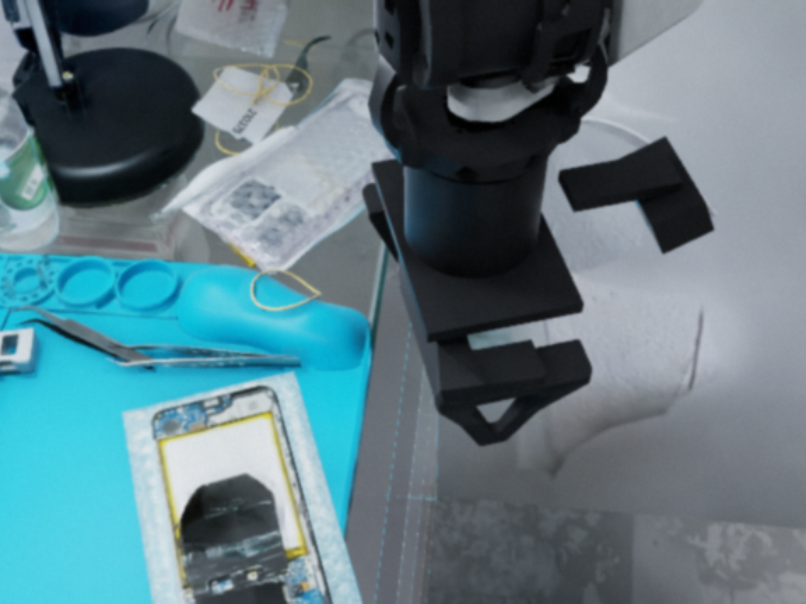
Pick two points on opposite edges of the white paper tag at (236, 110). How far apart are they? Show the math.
True size ≈ 5.9 cm
Edge pixels: (205, 94), (270, 128)
Apparent size = √((270 − 205)² + (128 − 94)²) = 73 px
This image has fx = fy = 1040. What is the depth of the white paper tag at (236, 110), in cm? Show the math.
Distance from the camera = focal length × true size ÷ apparent size = 1040 × 5.9 ÷ 73 = 84.1 cm
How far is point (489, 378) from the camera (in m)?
0.42
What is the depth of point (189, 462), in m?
0.60
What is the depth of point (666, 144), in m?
0.46
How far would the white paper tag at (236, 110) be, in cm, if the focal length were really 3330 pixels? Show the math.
Distance from the camera = focal length × true size ÷ apparent size = 3330 × 5.9 ÷ 73 = 269.1 cm
